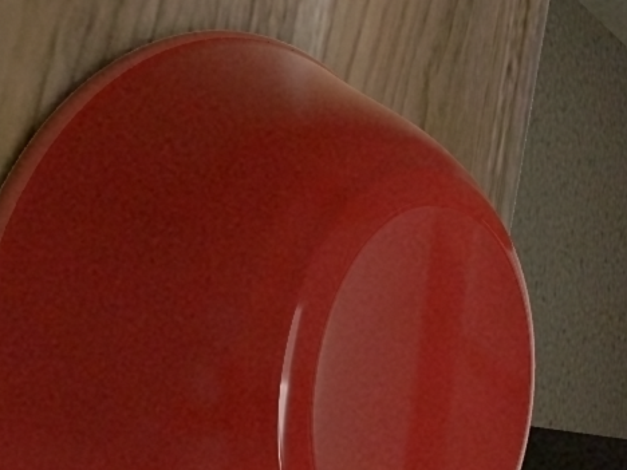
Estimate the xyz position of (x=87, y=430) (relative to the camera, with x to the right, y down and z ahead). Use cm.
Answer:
(-4.2, 3.6, 22.1)

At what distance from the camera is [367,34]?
0.328 meters

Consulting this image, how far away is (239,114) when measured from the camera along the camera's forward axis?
0.246 meters

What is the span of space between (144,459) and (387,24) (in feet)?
0.531

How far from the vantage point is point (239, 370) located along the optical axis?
0.714 feet

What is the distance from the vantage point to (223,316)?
0.219m

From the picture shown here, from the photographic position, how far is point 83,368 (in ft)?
0.728

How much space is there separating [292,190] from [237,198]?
0.011 metres

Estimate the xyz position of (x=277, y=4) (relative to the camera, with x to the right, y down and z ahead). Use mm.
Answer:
(-9, -57, 300)

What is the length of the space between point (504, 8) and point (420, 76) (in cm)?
5.3

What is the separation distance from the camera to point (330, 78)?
28.1 cm

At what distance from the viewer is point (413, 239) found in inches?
9.71

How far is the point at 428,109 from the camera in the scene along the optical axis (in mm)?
351

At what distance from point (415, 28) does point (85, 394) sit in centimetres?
16.9
